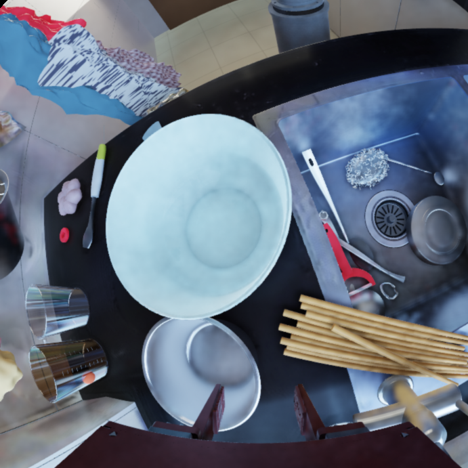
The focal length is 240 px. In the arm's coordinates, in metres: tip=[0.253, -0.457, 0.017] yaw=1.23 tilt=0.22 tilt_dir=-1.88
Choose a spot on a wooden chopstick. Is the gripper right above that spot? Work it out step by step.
Wooden chopstick: at (313, 336)
Going straight down, the gripper lands at: (275, 361)
Offset right in the picture ≈ 0.042 m
Offset up in the picture ≈ 0.035 m
Picture right, in the arm's axes = (cos(yaw), sin(yaw)) = (cos(1.23), sin(1.23)) = (0.334, 0.942)
Picture up, in the arm's axes = (-sin(yaw), cos(yaw)) = (-0.942, 0.334)
Move = offset right × picture right + offset up × picture up = 0.042 × (0.334, 0.942) + 0.035 × (-0.942, 0.334) = (-0.019, 0.051) m
Target = tip + move = (0.253, -0.457) + (-0.019, 0.051) = (0.234, -0.406) m
Distance to move = √((-0.019)² + 0.051²) = 0.054 m
Lined up (within 0.02 m)? 0.054 ≥ 0.02, so no
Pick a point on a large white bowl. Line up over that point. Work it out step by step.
Large white bowl: at (210, 229)
Going straight down, the gripper lands at: (275, 361)
Offset right in the picture ≈ -0.078 m
Offset up in the picture ≈ 0.153 m
Picture right, in the arm's axes = (cos(yaw), sin(yaw)) = (cos(1.23), sin(1.23)) = (0.334, 0.942)
Picture up, in the arm's axes = (-sin(yaw), cos(yaw)) = (-0.942, 0.334)
Move = offset right × picture right + offset up × picture up = -0.078 × (0.334, 0.942) + 0.153 × (-0.942, 0.334) = (-0.170, -0.022) m
Target = tip + move = (0.253, -0.457) + (-0.170, -0.022) = (0.083, -0.479) m
Distance to move = √((-0.170)² + (-0.022)²) = 0.171 m
Already lined up (within 0.02 m)? 0.171 ≥ 0.02, so no
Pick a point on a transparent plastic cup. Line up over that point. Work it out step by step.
Transparent plastic cup: at (60, 317)
Going straight down, the gripper lands at: (275, 361)
Offset right in the picture ≈ -0.301 m
Offset up in the picture ≈ 0.028 m
Picture right, in the arm's axes = (cos(yaw), sin(yaw)) = (cos(1.23), sin(1.23)) = (0.334, 0.942)
Picture up, in the arm's axes = (-sin(yaw), cos(yaw)) = (-0.942, 0.334)
Move = offset right × picture right + offset up × picture up = -0.301 × (0.334, 0.942) + 0.028 × (-0.942, 0.334) = (-0.127, -0.274) m
Target = tip + move = (0.253, -0.457) + (-0.127, -0.274) = (0.126, -0.731) m
Distance to move = √((-0.127)² + (-0.274)²) = 0.302 m
Already lined up (within 0.02 m)? 0.302 ≥ 0.02, so no
